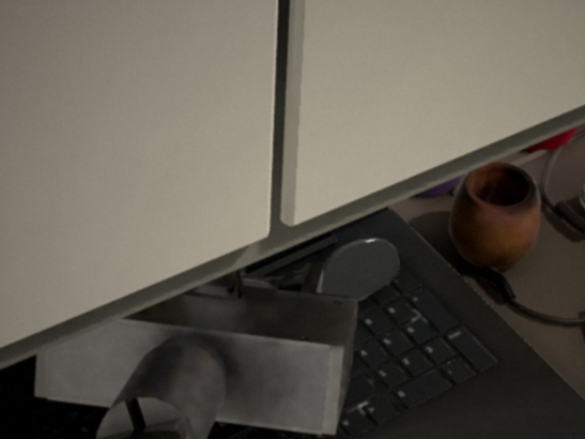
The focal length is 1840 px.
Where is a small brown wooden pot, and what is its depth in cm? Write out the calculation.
Pixel: (487, 198)
Edges: (486, 265), (505, 162)
Apparent span = sqrt((505 - 486)^2 + (265 - 162)^2) = 105 px
Real span ≈ 6.4 cm
Distance = focal length * real span / apparent span = 1840 * 6.4 / 105 = 112.2 cm
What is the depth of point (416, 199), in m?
1.19
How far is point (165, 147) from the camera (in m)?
0.51
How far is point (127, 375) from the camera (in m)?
0.85
